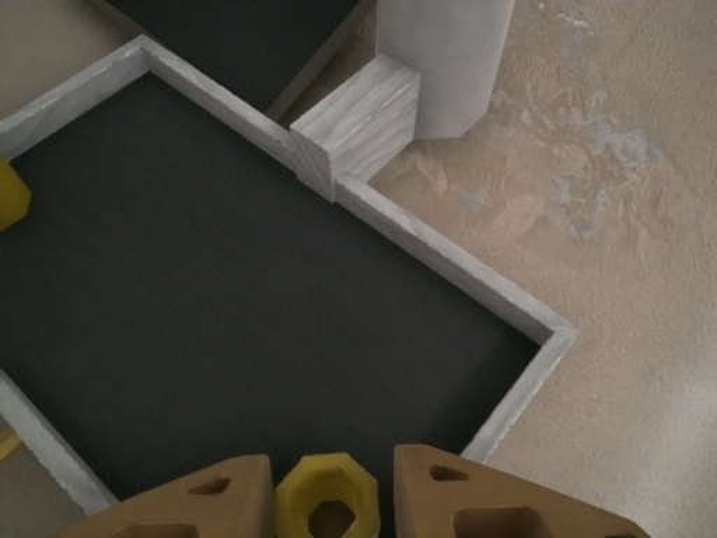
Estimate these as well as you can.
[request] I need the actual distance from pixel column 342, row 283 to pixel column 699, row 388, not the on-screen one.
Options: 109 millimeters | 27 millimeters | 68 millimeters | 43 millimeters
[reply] 109 millimeters
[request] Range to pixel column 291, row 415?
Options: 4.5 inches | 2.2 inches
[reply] 4.5 inches
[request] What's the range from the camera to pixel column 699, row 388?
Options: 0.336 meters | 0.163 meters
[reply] 0.163 meters
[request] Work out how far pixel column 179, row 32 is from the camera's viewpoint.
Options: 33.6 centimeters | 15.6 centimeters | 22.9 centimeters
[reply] 15.6 centimeters
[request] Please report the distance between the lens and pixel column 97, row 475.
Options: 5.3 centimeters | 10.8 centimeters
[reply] 10.8 centimeters
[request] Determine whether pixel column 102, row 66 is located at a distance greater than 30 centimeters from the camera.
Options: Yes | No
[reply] No
